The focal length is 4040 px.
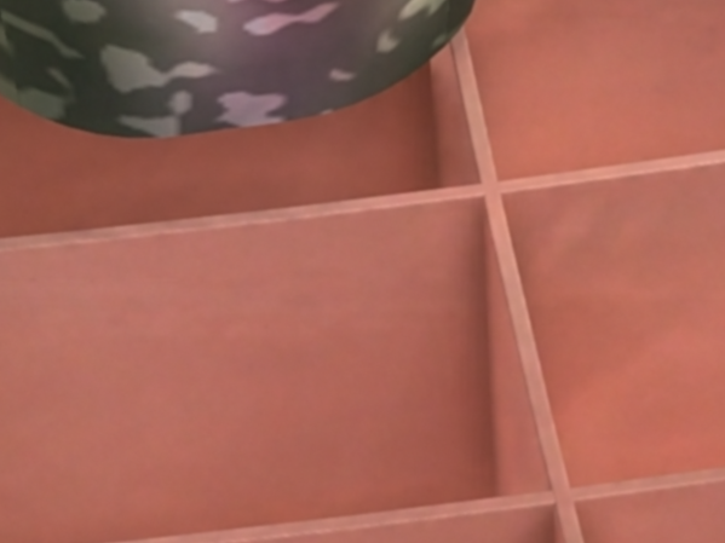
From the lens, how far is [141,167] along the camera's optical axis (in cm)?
64.1

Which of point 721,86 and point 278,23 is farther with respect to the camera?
point 721,86

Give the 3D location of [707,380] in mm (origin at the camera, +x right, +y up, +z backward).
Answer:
(52, -16, -607)

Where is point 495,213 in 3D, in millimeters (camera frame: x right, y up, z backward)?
(19, 8, -569)

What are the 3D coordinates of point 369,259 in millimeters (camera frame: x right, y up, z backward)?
(1, 2, -578)

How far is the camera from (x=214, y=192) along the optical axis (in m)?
0.648

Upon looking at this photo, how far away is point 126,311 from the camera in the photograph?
22.76 inches

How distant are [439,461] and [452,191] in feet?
0.182

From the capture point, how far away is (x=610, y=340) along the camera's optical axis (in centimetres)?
59.7

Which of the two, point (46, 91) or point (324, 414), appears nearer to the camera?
point (46, 91)

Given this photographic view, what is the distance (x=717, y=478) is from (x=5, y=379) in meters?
0.112

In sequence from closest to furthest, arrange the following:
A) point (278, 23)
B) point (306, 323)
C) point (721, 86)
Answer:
point (278, 23), point (306, 323), point (721, 86)

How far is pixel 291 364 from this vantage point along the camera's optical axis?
591 millimetres

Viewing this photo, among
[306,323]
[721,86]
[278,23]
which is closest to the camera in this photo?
[278,23]

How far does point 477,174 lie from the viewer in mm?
576

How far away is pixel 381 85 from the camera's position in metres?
0.572

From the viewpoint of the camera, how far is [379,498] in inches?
24.22

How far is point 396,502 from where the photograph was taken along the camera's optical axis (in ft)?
2.022

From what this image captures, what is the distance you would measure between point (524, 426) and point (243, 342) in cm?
5.1

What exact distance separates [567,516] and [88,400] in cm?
9.2
